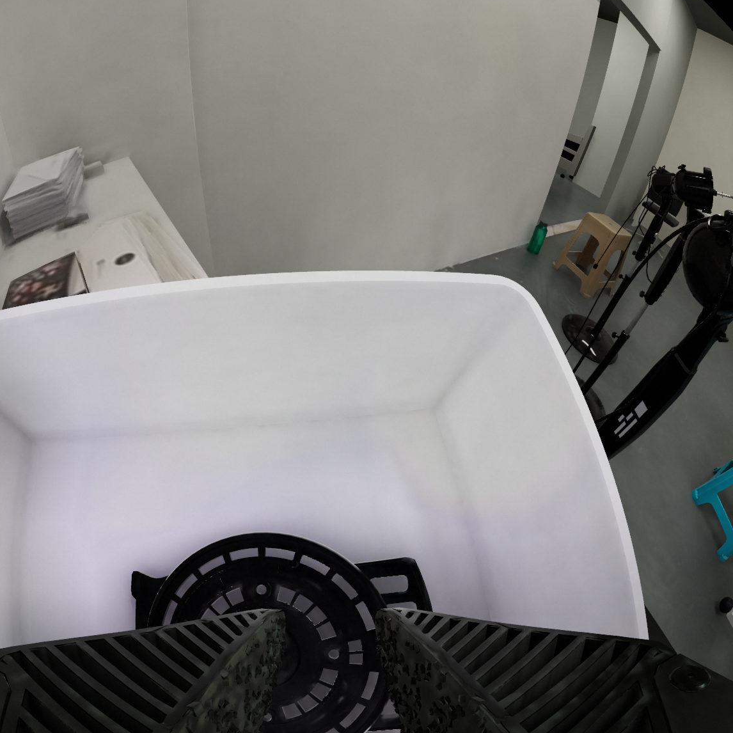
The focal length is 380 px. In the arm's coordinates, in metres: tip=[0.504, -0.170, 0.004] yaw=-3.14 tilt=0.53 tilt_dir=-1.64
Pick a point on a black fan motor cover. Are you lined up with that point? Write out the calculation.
Black fan motor cover: pixel (341, 702)
Going straight down, the gripper lands at: (317, 638)
Error right in the image: about 0.010 m
Error up in the image: about -0.030 m
Image right, in the arm's axes = (cos(yaw), sin(yaw)) = (cos(-3.14), sin(-3.14)) = (-1.000, -0.002)
Image up, in the arm's axes = (-sin(yaw), cos(yaw)) = (0.002, -1.000)
Move = error right * image right + error up * image up = 0.010 * (-1.000, -0.002) + (-0.030) * (0.002, -1.000) = (-0.010, 0.030) m
Target = tip + move = (0.504, -0.170) + (-0.010, 0.030) = (0.494, -0.140) m
Length of the move = sqrt((-0.010)^2 + 0.030^2) = 0.032 m
Lined up (within 0.02 m)? 0.032 >= 0.02, so no
